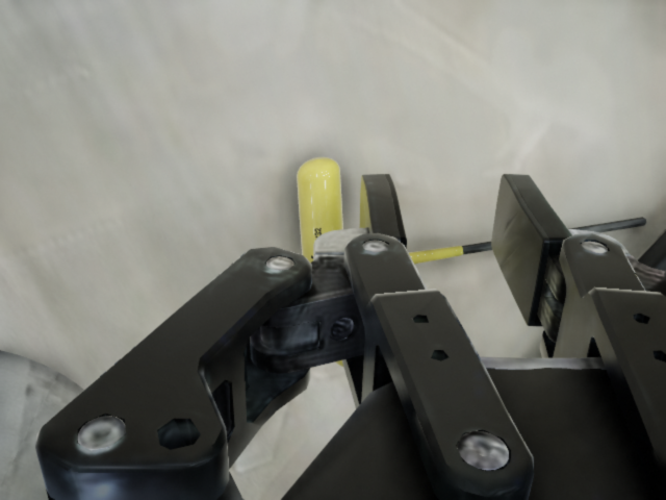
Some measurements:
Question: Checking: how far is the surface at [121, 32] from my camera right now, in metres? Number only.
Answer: 0.189

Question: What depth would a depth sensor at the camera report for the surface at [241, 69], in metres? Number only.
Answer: 0.195

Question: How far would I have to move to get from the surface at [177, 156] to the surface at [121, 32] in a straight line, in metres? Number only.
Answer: 0.039

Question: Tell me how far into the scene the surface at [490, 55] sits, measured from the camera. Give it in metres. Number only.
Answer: 0.194

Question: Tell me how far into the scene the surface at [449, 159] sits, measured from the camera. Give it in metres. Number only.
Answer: 0.210

